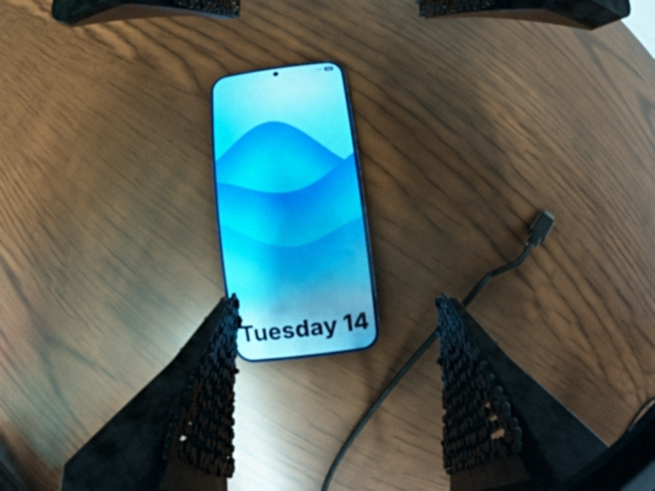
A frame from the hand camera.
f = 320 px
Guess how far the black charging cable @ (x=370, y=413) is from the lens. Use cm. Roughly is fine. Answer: 15 cm
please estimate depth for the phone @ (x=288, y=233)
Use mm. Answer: 155 mm
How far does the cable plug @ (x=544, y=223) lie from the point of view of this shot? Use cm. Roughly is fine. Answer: 15 cm
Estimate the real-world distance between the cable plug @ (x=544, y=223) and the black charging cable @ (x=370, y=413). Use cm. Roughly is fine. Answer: 15 cm
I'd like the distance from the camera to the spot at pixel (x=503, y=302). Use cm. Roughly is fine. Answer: 16 cm
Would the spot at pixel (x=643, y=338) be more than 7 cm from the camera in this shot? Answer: yes
